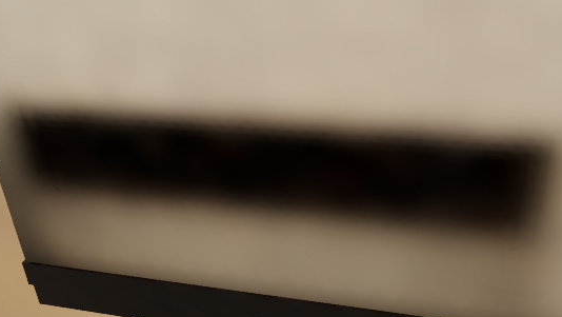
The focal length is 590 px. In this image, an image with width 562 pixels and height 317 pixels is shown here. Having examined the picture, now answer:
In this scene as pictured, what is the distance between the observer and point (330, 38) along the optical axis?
1445 mm

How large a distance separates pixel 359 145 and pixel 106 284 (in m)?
1.074

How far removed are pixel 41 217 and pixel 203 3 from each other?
1003 millimetres

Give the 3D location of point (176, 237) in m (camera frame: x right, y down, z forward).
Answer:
(-0.334, 0.252, 1.899)

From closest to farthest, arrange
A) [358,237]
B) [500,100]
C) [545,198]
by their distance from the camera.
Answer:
[500,100] → [545,198] → [358,237]

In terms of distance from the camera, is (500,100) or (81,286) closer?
(500,100)

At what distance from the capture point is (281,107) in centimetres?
157.3

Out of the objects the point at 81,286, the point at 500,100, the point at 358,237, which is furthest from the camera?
the point at 81,286

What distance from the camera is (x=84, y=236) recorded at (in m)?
2.007

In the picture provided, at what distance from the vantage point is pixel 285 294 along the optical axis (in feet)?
6.207

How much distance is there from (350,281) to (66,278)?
1.026 metres

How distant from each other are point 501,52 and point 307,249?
31.31 inches

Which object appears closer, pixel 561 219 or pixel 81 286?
pixel 561 219

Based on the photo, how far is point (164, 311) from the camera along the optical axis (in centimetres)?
208.1

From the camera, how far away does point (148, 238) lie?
6.341 feet

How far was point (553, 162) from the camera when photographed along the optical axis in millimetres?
1447

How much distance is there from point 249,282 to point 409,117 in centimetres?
78.1

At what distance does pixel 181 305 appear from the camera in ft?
6.662

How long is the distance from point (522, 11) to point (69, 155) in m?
1.351

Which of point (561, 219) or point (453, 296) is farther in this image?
point (453, 296)

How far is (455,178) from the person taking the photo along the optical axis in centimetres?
153.8

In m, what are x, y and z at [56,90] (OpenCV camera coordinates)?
(-0.660, -0.201, 1.742)

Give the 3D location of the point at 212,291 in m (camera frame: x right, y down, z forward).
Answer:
(-0.227, 0.436, 1.958)
